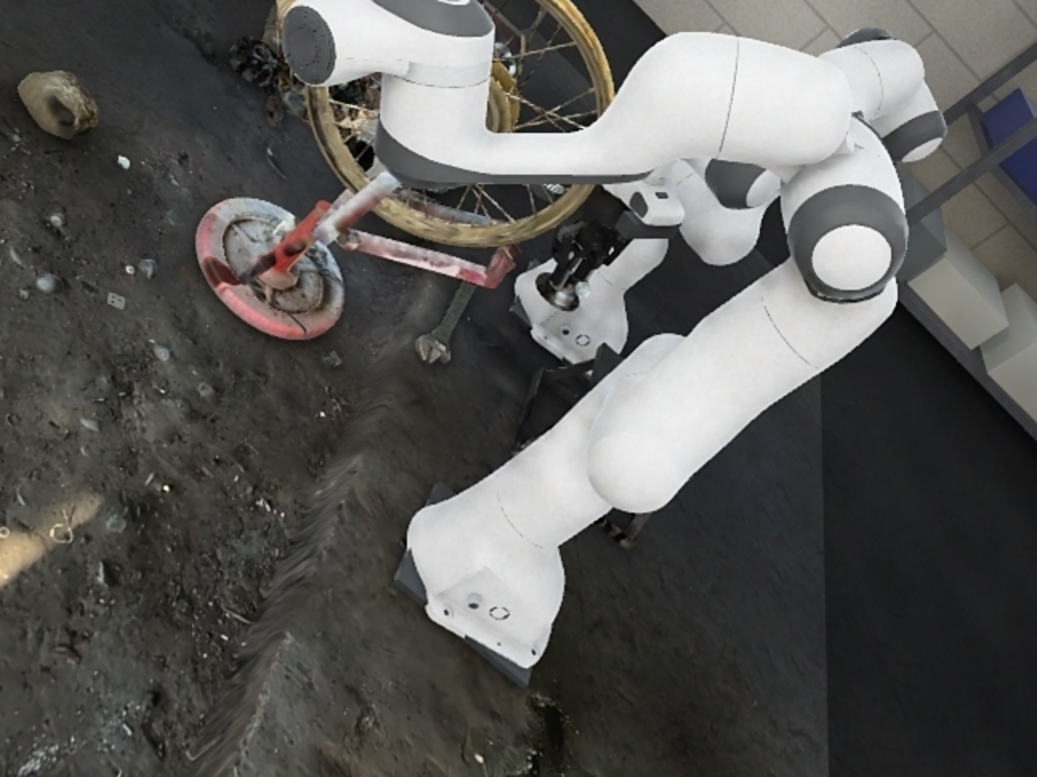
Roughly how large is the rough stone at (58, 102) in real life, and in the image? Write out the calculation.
Actual size ≈ 9.2 cm
Edge pixels: (35, 73), (85, 135)
Size in the image = √((85 − 35)² + (135 − 73)²) = 80 px
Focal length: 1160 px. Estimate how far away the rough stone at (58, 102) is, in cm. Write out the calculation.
Distance from the camera = focal length × actual size / size in the image = 1160 × 9.2 / 80 = 133.4 cm
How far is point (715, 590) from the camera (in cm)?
176.2
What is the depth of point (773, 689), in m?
1.71
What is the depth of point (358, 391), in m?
1.54
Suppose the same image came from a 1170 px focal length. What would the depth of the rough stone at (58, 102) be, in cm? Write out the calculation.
Distance from the camera = focal length × actual size / size in the image = 1170 × 9.2 / 80 = 134.6 cm
